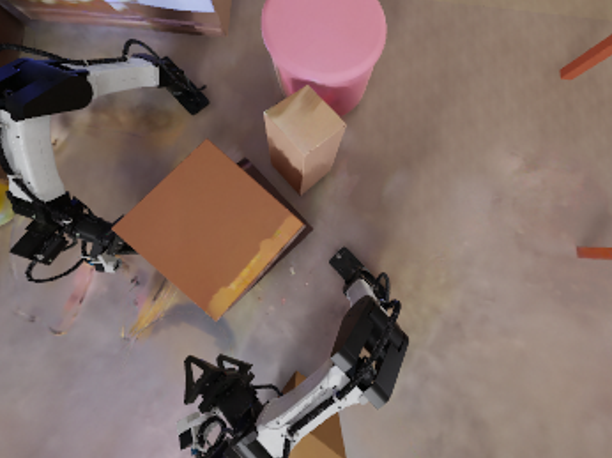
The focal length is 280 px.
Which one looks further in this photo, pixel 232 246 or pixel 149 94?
pixel 149 94

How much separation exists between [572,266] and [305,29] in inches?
42.53

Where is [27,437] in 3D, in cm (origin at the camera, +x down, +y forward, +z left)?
(50.7, 87.8, 67.7)

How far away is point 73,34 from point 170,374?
3.453 feet

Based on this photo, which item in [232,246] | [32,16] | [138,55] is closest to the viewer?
[232,246]

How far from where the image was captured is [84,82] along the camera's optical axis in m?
0.554

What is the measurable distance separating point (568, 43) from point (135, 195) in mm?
1573

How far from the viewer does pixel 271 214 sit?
2.054ft

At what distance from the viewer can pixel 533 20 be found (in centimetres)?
81.9

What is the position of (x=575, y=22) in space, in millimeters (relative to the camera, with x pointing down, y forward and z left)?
(-784, 809, -1024)

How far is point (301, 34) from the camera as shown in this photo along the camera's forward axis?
0.613m

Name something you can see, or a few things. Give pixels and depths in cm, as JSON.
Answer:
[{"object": "brown box", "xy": [195, 230], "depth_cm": 63.2}, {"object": "pink stool", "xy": [347, 22], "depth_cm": 60.7}, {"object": "carton", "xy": [298, 137], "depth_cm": 58.3}]

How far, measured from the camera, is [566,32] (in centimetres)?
81.1

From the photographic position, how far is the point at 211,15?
77.9 cm

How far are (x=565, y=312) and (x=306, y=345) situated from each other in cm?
82.1

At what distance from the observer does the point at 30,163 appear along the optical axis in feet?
1.864

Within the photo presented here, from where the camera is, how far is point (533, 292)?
31.72 inches

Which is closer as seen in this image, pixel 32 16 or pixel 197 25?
pixel 197 25
